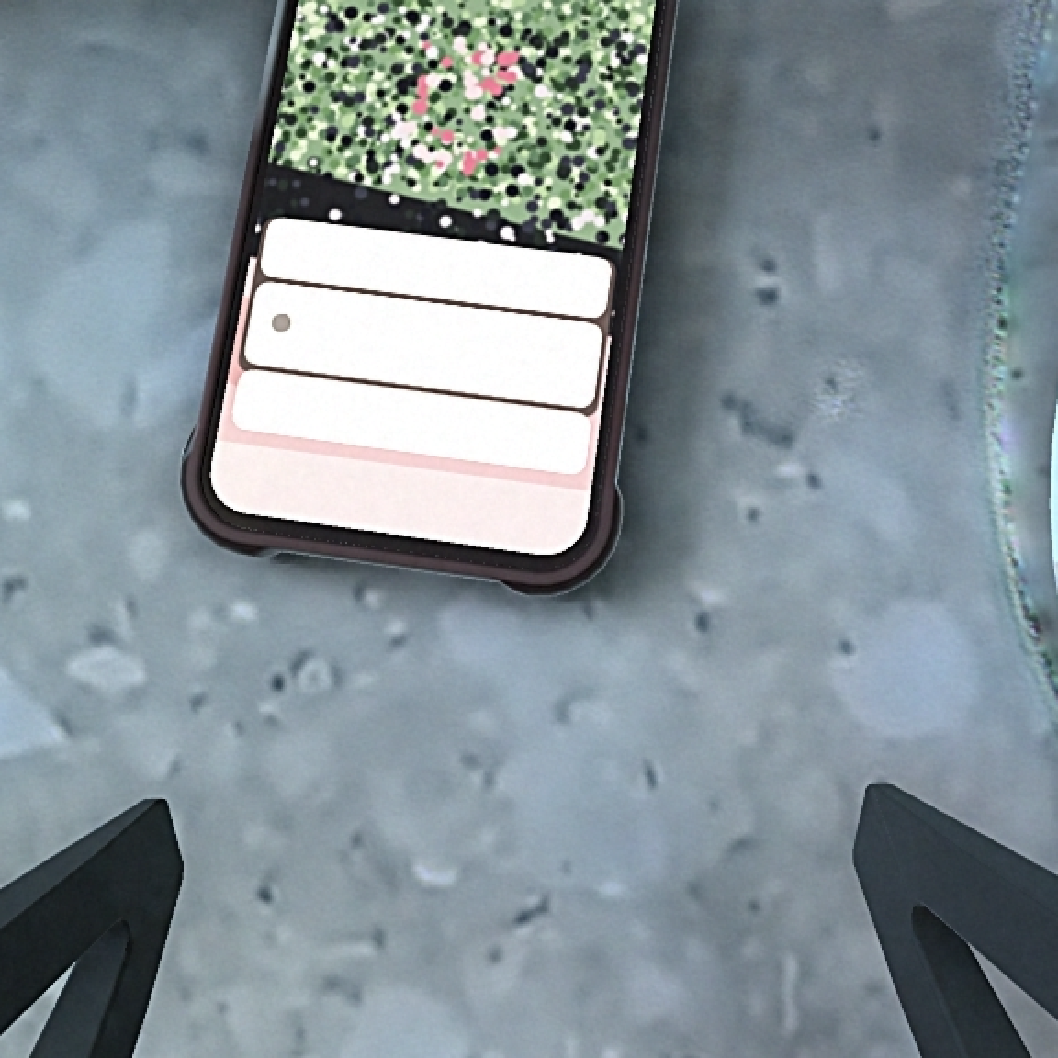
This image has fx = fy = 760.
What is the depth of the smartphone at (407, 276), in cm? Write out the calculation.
Physical span: about 8.0 cm
Endpoints: (228, 257), (638, 302)
Apparent span = sqrt((638 - 228)^2 + (302 - 257)^2) = 412 px
Depth = focal length * physical span / apparent span = 760 * 8.0 / 412 = 14.8 cm
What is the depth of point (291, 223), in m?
0.149
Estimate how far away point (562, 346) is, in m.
0.145
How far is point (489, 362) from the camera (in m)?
0.145
